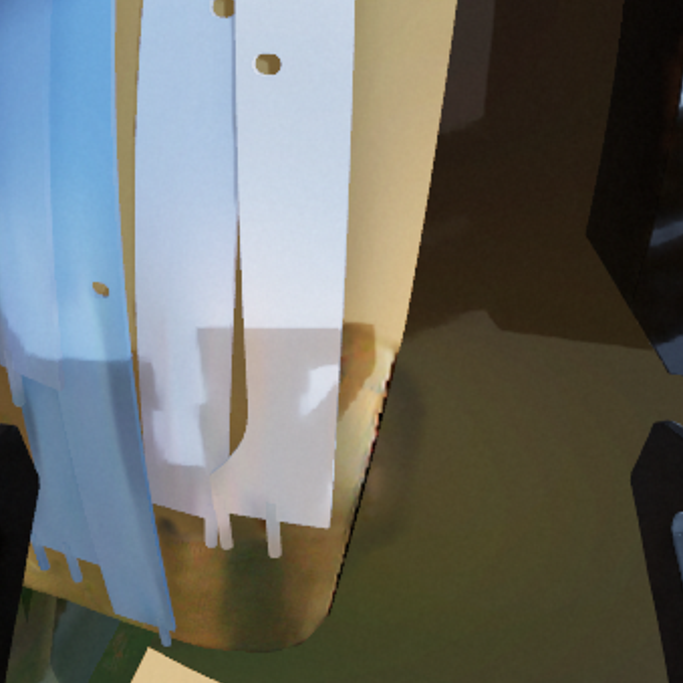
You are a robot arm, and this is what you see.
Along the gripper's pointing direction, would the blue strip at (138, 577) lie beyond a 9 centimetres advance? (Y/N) N
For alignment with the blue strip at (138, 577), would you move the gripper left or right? Left
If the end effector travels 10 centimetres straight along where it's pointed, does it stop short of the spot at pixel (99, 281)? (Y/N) N
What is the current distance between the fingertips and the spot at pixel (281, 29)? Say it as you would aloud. Ten centimetres
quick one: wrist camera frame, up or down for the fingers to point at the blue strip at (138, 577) Down
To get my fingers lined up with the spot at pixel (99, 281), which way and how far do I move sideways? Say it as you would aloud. Seven centimetres left
